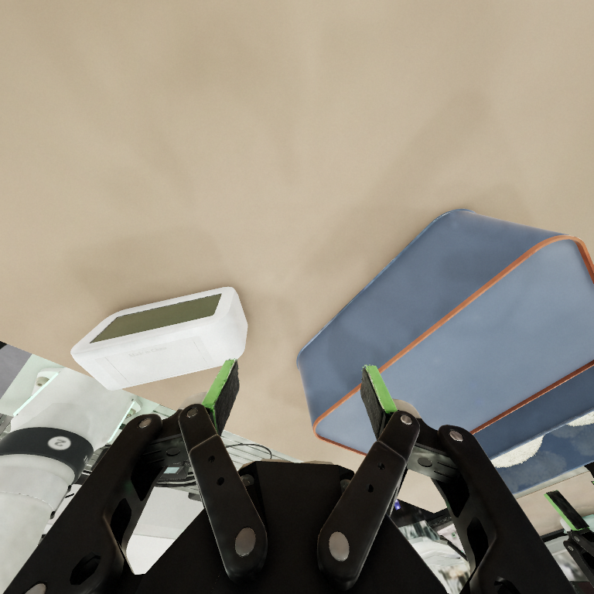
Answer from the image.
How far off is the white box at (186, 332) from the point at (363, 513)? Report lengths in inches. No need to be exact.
6 inches
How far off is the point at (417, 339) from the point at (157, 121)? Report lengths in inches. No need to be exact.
10 inches
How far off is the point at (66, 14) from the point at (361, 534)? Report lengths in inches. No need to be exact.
12 inches
